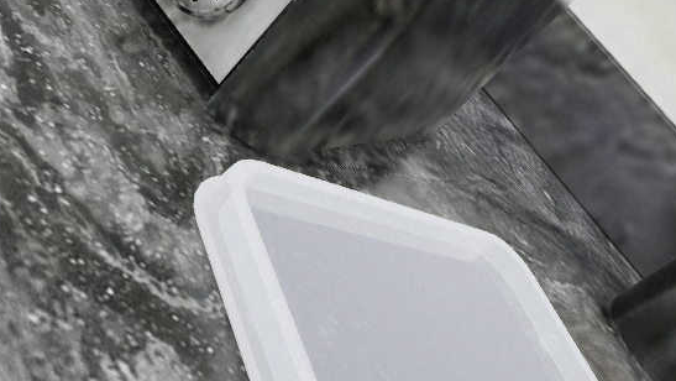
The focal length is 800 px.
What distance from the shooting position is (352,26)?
0.320 m

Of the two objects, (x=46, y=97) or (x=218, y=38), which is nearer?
(x=46, y=97)

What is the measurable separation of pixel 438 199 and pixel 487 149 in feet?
0.485

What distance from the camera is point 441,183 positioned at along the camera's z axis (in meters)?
0.485

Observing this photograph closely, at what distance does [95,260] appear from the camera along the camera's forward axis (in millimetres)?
245

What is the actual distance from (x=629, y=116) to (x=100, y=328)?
1.721 ft

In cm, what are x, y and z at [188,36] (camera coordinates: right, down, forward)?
(-6.4, -6.6, 34.4)

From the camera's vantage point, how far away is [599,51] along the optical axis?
0.650 m

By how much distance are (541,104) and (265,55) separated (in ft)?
1.323

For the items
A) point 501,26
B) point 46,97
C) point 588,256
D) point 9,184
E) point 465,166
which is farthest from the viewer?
point 588,256

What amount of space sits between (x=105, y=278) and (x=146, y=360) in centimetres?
2.9

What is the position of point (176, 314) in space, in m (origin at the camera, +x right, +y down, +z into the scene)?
(-0.051, 0.039, 0.253)

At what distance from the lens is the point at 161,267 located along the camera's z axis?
26.3cm

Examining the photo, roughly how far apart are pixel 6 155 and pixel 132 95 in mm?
77

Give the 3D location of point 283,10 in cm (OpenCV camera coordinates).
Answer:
(-2.3, -7.5, 33.4)

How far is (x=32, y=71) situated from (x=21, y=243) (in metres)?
0.082

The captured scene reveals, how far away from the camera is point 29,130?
26.3 centimetres

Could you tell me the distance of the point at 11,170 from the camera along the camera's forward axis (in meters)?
0.246

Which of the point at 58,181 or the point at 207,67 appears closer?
the point at 58,181

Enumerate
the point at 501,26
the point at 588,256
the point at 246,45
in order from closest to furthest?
the point at 246,45 < the point at 501,26 < the point at 588,256

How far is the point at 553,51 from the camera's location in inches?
26.35

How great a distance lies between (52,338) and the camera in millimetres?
215

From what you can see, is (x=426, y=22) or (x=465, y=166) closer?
(x=426, y=22)
